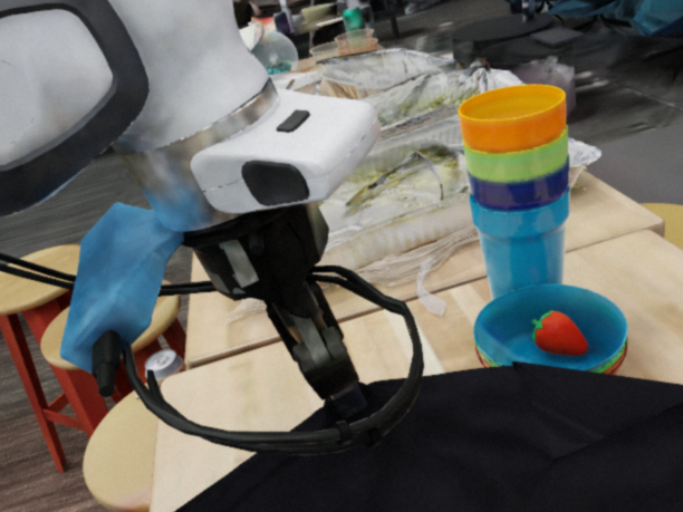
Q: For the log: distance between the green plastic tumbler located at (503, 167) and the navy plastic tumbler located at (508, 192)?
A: 2.3 centimeters
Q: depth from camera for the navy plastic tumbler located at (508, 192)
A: 51.4 centimeters
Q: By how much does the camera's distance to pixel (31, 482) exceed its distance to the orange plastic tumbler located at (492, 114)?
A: 144.5 centimeters
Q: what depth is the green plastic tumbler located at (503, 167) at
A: 50.4 centimeters
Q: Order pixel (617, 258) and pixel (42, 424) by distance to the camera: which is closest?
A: pixel (617, 258)
